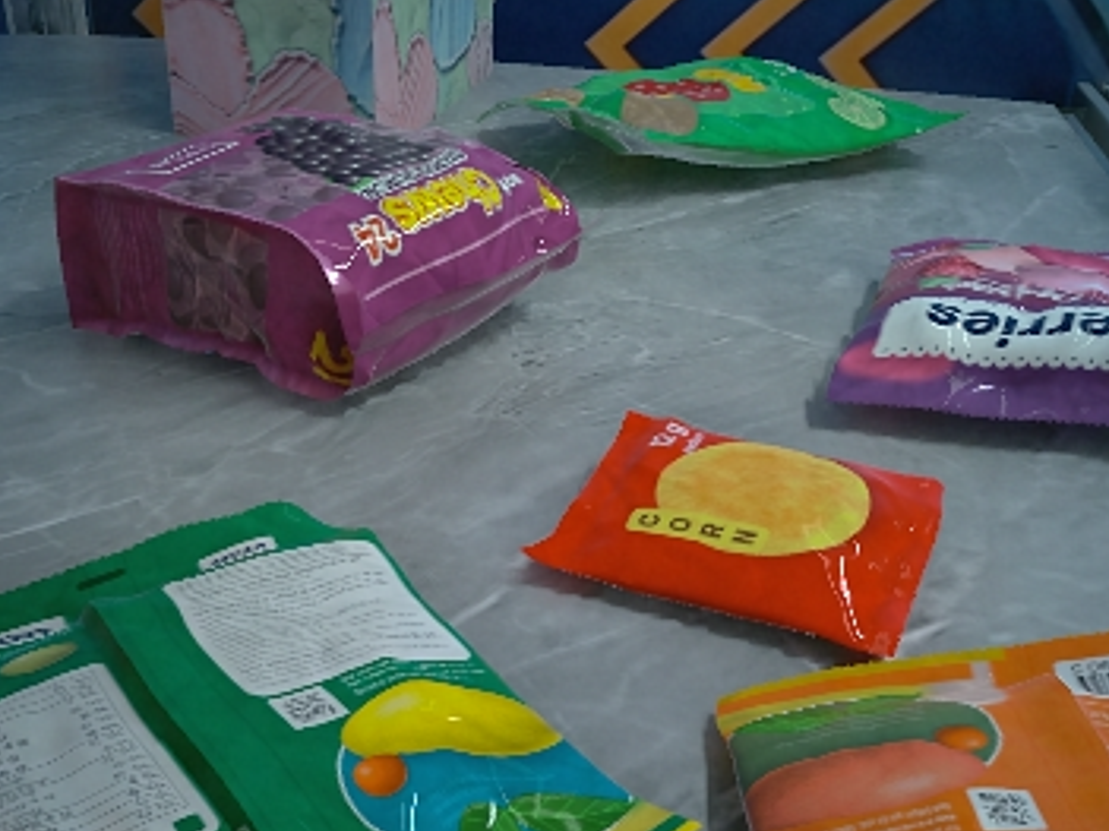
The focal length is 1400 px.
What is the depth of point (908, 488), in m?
0.408
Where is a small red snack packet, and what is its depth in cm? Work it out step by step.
Position in the image: (791, 538)
Edges: (585, 484), (922, 570)
Size in the image = √((922 - 585)² + (570 - 484)²) = 348 px
Actual size ≈ 9.9 cm
Depth = focal length × actual size / size in the image = 1400 × 9.9 / 348 = 39.8 cm
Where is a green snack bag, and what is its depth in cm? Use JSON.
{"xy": [248, 709], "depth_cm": 28.4}
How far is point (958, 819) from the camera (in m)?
0.266
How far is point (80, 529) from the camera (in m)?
0.400
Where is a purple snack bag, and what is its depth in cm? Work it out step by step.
Position in the image: (266, 210)
Edges: (57, 220), (534, 284)
Size in the image = √((534 - 57)² + (284 - 220)²) = 481 px
Actual size ≈ 17.1 cm
Depth = focal length × actual size / size in the image = 1400 × 17.1 / 481 = 49.8 cm
